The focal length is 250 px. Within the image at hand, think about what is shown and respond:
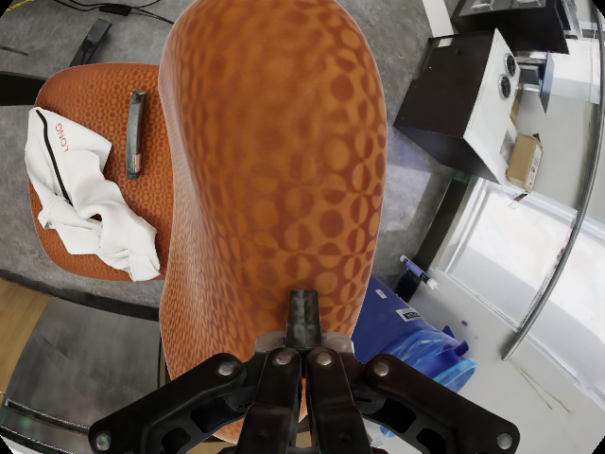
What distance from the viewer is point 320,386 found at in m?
0.064

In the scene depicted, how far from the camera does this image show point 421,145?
1230mm

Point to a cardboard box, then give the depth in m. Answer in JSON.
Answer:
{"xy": [522, 179], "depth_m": 0.910}

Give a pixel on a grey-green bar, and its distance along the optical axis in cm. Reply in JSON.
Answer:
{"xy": [135, 134], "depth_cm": 38.6}

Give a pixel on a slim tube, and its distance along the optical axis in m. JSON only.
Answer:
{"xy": [407, 263], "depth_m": 1.503}

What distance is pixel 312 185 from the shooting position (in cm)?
10.2

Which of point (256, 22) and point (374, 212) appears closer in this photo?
point (256, 22)

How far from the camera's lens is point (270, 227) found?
107mm

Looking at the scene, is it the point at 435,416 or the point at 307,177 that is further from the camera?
the point at 307,177

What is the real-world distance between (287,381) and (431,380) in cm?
4.5

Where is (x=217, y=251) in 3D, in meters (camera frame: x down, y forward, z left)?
(0.014, 0.139, 0.049)

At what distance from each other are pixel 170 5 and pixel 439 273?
194.8 cm

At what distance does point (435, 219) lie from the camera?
5.000 feet

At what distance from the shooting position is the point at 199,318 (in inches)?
8.80

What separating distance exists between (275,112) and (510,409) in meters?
1.554

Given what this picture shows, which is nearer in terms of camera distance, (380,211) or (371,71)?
(371,71)

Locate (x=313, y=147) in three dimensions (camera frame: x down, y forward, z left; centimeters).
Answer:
(-3.2, 9.7, -0.4)

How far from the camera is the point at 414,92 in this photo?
3.485 feet

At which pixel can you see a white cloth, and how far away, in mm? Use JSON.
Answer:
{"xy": [52, 150], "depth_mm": 341}

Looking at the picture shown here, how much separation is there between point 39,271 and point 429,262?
2.277 meters

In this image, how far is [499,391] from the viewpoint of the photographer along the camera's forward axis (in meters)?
0.821
